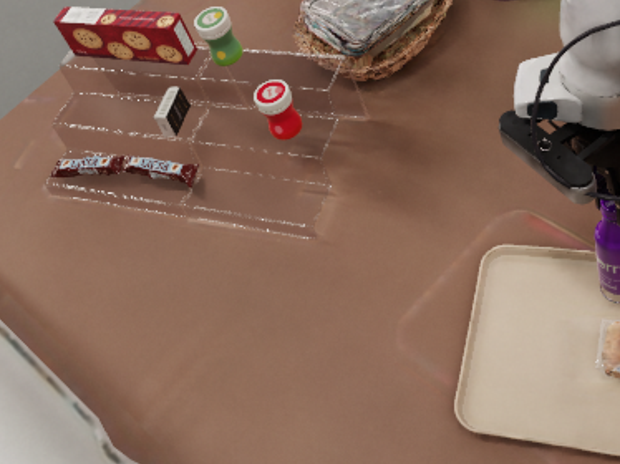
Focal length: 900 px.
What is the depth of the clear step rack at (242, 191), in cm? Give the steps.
Real size: about 28.1 cm
Opposite edges: (267, 231), (290, 51)
Size in the image = sqrt((290 - 267)^2 + (231 - 51)^2) = 181 px
Depth = focal length * real size / size in the image = 900 * 28.1 / 181 = 139.7 cm
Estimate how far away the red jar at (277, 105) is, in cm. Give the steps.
Real size: about 9.5 cm
Opposite edges: (265, 81), (293, 137)
Size in the image = sqrt((293 - 265)^2 + (137 - 81)^2) = 63 px
Depth = focal length * real size / size in the image = 900 * 9.5 / 63 = 135.7 cm
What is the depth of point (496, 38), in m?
1.535
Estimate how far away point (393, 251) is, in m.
1.301
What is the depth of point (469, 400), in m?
1.117
